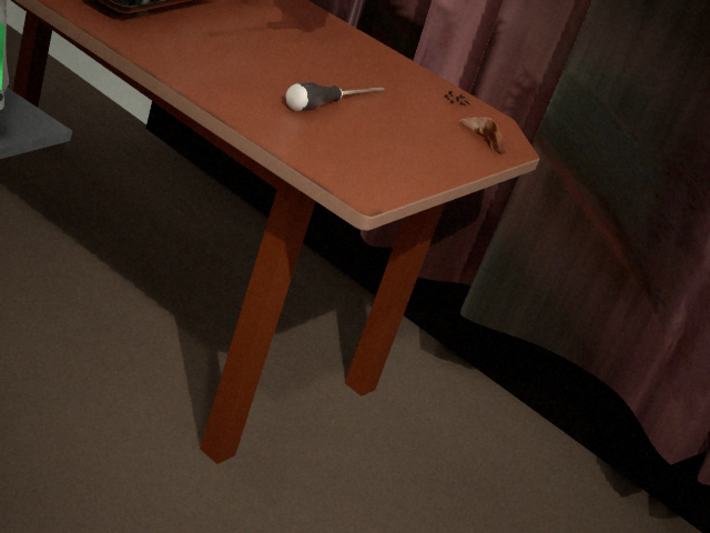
Measured in 3D, the distance from the black handled screwdriver at <306, 102> to the curved brown scrap at <493, 133> is 0.8 feet.
Measured in 3D, the distance from the surface at <507, 176> to the surface at <72, 510> is 2.2 feet.
Measured in 3D, the distance from the surface at <621, 207> to the surface at <327, 33> is 1.5 feet.
Measured in 3D, the distance from the surface at <702, 20> to the surface at <414, 393> is 2.3 feet.
The depth of the surface at <621, 207> is 5.9 feet.
The black handled screwdriver at <306, 102> appears at a camera distance of 5.2 feet.
